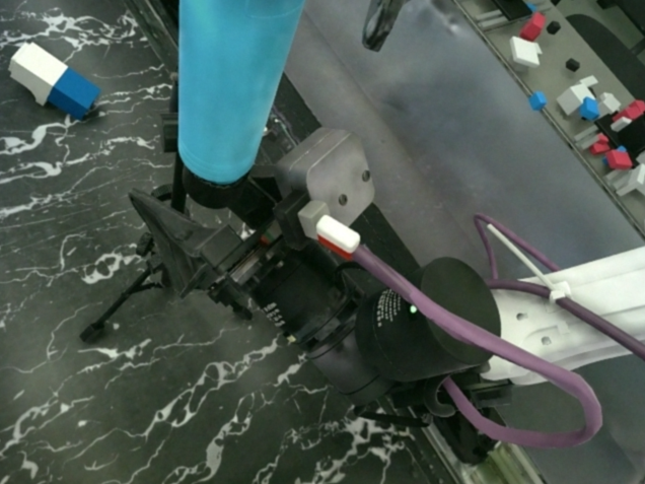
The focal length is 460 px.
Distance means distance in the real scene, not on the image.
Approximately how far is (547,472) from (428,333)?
454 mm

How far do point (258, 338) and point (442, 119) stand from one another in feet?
1.54

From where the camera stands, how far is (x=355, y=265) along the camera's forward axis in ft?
0.85

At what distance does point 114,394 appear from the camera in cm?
43.3

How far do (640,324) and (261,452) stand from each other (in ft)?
1.15

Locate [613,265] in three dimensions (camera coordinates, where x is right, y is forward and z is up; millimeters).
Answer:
(167, 266, -13)

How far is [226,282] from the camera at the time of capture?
321 mm

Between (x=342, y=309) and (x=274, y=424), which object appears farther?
(x=274, y=424)

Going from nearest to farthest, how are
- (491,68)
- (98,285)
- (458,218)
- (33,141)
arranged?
(98,285) → (33,141) → (458,218) → (491,68)

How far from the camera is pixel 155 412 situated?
438 millimetres

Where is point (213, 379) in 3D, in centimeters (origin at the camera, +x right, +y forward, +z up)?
(-11.0, 46.7, -13.9)

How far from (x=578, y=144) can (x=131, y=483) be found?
87.3 cm

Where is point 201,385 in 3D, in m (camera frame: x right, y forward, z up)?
(-0.121, 0.461, -0.143)

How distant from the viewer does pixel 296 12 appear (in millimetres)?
122

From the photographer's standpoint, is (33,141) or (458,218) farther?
(458,218)

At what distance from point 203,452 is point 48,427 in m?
0.14

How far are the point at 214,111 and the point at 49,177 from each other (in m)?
0.43

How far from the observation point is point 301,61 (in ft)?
2.27

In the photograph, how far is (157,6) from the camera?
25.30 inches

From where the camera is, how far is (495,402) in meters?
0.42

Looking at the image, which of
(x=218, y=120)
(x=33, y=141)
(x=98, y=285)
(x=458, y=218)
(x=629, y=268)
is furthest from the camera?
(x=458, y=218)

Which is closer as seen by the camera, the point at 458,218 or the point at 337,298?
the point at 337,298

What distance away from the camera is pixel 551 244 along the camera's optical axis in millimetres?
711
